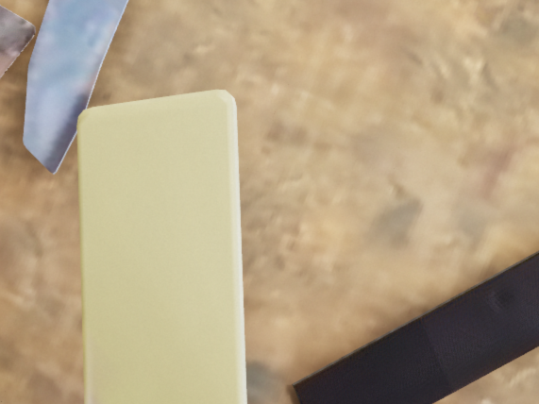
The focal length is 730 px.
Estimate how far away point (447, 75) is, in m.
0.139
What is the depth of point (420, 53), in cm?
14.0
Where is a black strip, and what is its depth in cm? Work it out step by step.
Location: (417, 345)
Edges: (467, 289), (506, 363)
Span in pixels = sqrt((506 - 467)^2 + (363 - 289)^2) = 84 px
True span ≈ 1.5 cm
Distance from the camera = focal length * true span / span in pixels = 730 * 1.5 / 84 = 13.0 cm
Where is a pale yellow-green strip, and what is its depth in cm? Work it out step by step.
Location: (172, 312)
Edges: (82, 318), (243, 312)
Span in pixels = sqrt((243 - 82)^2 + (318 - 312)^2) = 161 px
True span ≈ 1.9 cm
Distance from the camera = focal length * true span / span in pixels = 730 * 1.9 / 161 = 8.6 cm
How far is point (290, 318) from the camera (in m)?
0.138
